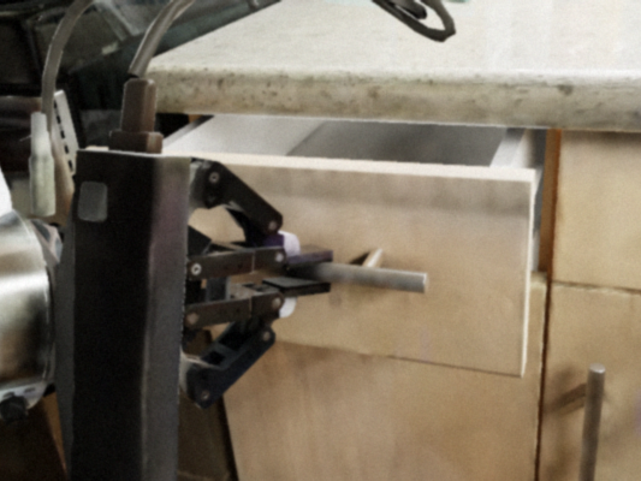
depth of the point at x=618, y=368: 21.7in
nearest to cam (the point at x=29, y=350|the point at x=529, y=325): The point at x=29, y=350
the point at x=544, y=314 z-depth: 22.0in
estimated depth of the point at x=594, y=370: 20.5in
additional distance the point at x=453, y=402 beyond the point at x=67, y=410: 14.0in
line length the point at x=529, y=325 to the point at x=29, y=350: 15.6in
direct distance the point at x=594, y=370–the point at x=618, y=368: 1.7in
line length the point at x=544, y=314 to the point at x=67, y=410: 15.5in
